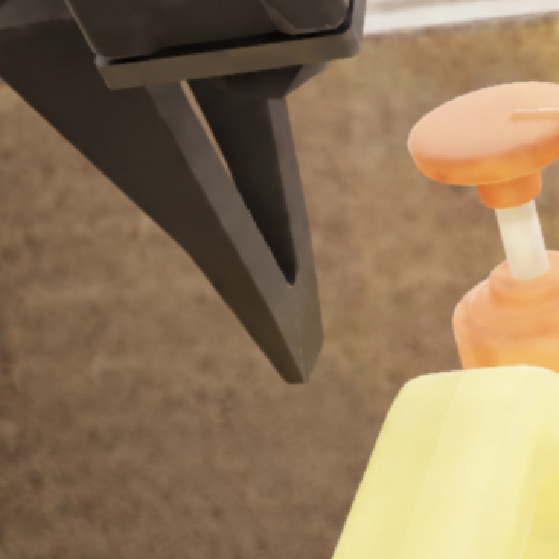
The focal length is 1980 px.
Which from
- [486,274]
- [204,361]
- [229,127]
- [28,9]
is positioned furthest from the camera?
[204,361]

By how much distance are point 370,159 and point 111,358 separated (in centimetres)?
10.2

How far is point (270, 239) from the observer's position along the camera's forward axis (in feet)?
1.013

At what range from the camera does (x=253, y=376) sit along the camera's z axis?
0.542 metres

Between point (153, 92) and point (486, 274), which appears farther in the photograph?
point (486, 274)

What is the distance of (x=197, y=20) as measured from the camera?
18.0cm

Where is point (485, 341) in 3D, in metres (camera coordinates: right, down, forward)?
(0.037, 0.011, 0.354)

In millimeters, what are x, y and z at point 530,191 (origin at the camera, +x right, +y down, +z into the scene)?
(44, -16, 347)

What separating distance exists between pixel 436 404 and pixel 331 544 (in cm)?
26.5

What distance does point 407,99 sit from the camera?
19.28 inches

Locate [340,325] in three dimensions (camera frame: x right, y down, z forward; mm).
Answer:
(16, 12, 526)

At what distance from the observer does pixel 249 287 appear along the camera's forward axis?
0.952 ft

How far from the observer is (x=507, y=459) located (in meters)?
0.287

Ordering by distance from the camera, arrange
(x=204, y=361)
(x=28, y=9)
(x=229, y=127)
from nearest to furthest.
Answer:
1. (x=28, y=9)
2. (x=229, y=127)
3. (x=204, y=361)

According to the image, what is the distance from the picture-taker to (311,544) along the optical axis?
1.848 ft

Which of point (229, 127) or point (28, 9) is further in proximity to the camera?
point (229, 127)

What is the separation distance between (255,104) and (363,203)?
20.2cm

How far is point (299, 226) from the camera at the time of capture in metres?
0.312

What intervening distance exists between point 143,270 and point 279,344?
240mm

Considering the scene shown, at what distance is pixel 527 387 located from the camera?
304 mm

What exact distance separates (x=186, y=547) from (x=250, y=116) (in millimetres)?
290

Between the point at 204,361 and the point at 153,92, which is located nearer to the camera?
the point at 153,92

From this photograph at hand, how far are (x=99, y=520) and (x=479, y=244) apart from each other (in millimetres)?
153
